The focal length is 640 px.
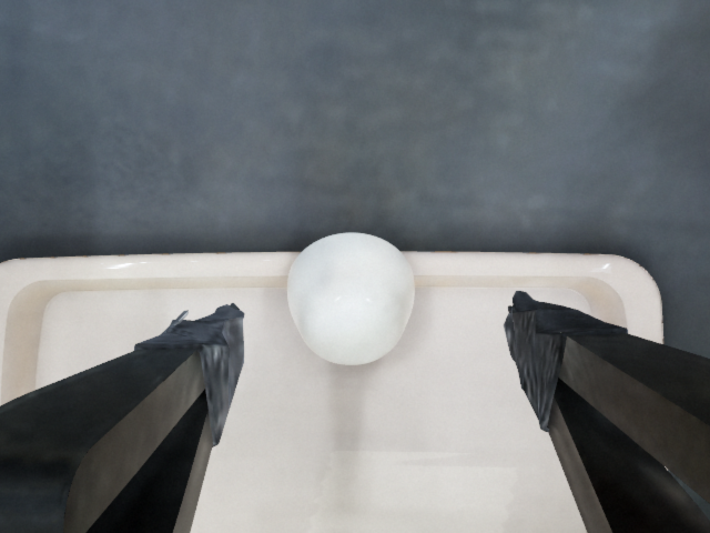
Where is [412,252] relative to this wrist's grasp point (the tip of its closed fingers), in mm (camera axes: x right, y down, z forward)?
(13, -15, 49)

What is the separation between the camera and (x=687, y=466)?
0.267 feet

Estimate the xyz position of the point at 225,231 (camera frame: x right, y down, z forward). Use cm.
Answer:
(-4.2, -1.1, 20.6)

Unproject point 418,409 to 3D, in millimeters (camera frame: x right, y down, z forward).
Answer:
(21, 47, 213)

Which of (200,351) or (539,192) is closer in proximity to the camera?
(200,351)

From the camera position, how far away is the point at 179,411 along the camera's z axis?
10.6 cm

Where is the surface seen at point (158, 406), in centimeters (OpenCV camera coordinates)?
(-3.0, 2.1, 9.6)

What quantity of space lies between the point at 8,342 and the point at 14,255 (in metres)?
0.028

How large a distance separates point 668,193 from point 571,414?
11.6 centimetres

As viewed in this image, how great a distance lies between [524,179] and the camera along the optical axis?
205 millimetres

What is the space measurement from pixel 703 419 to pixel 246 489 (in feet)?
0.555

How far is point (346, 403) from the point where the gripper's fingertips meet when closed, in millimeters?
73

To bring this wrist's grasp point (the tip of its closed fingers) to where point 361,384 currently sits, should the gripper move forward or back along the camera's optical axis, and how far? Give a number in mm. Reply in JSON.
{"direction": "forward", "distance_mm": 63}

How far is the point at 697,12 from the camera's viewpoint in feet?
0.648

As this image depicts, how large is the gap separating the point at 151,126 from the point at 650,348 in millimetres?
157

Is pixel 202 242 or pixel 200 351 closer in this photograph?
pixel 200 351

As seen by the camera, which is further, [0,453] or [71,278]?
[71,278]

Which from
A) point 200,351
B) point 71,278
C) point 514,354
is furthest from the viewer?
point 71,278

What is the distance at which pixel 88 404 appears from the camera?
0.088 m

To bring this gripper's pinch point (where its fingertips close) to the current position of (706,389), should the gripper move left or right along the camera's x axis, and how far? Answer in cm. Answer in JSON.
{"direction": "right", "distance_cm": 4.3}

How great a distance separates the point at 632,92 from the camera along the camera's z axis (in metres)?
0.201

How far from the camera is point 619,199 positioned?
0.206m

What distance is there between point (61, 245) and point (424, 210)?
11.8 cm

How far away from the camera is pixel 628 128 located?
0.666 feet

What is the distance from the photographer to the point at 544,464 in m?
0.217

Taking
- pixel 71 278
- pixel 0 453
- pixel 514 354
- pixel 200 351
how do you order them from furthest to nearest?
pixel 71 278
pixel 514 354
pixel 200 351
pixel 0 453

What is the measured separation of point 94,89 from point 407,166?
0.101 metres
